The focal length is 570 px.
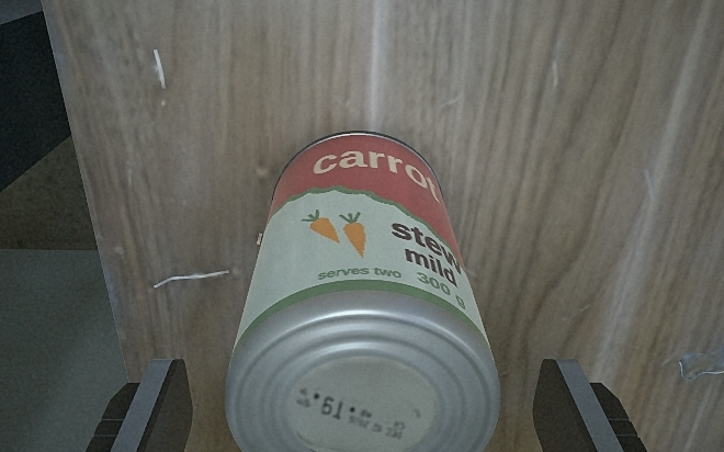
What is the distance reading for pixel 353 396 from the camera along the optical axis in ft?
0.426

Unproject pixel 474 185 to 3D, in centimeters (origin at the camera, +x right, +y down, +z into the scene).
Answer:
(4.3, -1.5, 21.6)

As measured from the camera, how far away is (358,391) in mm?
129

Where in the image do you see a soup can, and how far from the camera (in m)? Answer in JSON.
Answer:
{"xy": [341, 311], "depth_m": 0.117}

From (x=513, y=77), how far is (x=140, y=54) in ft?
0.419

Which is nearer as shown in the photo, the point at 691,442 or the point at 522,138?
the point at 522,138

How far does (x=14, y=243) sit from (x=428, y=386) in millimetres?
1347

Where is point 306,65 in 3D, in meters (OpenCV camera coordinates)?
(-0.019, -0.055, 0.193)

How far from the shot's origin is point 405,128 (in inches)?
8.05

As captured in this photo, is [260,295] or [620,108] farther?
[620,108]

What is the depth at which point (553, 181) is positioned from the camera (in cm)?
21.6

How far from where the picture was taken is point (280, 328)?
11.9 centimetres

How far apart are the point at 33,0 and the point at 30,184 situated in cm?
60.9

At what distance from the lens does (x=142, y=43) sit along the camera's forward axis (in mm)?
188

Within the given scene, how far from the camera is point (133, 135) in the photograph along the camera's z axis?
204 mm

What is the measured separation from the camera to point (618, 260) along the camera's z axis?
23.4 centimetres

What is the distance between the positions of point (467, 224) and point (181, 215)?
0.112m

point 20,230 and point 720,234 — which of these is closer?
point 720,234
